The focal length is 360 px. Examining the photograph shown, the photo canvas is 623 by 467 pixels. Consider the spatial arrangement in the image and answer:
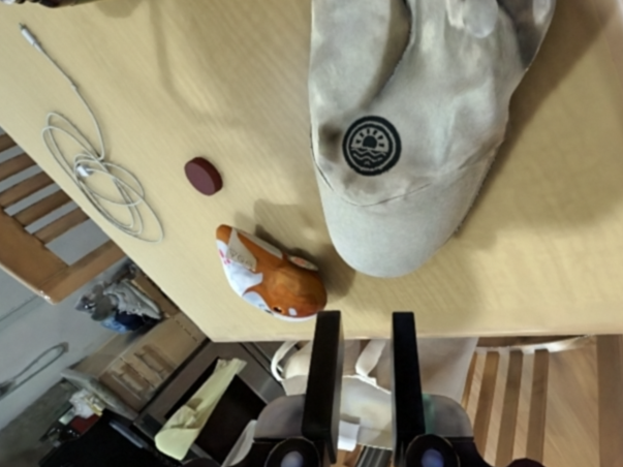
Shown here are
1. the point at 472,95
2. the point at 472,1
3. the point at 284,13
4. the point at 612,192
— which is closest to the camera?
the point at 472,1

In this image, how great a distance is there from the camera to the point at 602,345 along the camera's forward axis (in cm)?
45.2

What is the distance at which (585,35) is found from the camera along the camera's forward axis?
0.490 feet

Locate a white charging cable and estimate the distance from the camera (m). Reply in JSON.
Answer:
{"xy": [80, 169], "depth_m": 0.562}

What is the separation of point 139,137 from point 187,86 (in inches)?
5.03

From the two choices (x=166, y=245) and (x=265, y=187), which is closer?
(x=265, y=187)

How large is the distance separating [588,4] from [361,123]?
126 mm

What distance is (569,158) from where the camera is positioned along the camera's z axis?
0.183 m

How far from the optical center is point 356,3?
0.576 feet

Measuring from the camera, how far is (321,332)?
109 mm

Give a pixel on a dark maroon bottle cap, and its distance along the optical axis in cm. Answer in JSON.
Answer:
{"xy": [206, 181], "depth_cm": 39.2}

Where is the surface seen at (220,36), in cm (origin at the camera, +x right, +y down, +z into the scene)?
(-6.2, -14.6, 28.2)

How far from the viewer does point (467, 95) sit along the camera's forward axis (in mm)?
143

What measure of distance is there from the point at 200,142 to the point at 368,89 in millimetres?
219

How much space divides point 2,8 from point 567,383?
181.1 centimetres

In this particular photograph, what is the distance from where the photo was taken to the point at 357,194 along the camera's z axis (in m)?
0.215

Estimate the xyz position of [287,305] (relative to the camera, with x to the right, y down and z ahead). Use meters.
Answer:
(-0.018, 0.069, 0.363)

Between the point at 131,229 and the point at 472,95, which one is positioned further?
the point at 131,229

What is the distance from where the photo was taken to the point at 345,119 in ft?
0.733
